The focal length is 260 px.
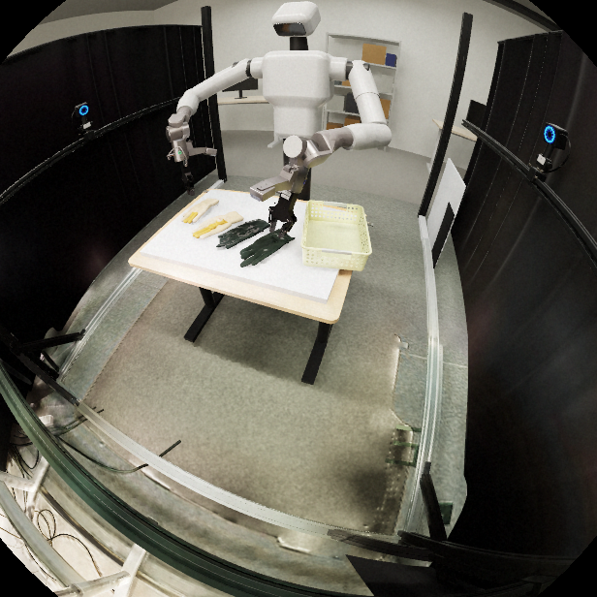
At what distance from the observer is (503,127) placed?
35.14 inches

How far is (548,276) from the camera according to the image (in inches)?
23.51

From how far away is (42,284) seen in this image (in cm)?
95.7

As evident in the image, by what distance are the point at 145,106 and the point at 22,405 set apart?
1890 mm

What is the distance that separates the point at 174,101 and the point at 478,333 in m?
2.48

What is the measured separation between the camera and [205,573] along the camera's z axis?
18.8 centimetres

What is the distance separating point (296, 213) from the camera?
0.99m

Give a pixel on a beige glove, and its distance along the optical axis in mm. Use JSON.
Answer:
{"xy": [200, 233], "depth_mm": 879}

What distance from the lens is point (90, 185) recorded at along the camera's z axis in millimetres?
1095

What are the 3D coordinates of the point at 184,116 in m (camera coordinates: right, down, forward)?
(-0.428, -0.687, 0.757)

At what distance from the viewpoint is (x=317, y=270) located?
0.78 meters

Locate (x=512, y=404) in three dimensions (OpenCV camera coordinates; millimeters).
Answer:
(708, 348, 612)

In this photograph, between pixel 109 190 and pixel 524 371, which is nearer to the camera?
pixel 524 371

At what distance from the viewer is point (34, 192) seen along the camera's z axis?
0.75m

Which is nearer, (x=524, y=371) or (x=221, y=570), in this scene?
(x=221, y=570)

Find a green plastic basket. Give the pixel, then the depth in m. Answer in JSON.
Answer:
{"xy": [330, 242], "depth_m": 0.870}

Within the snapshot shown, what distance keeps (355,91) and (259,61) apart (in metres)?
0.41

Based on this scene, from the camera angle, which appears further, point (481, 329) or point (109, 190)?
point (109, 190)

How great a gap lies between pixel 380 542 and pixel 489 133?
80.39 inches
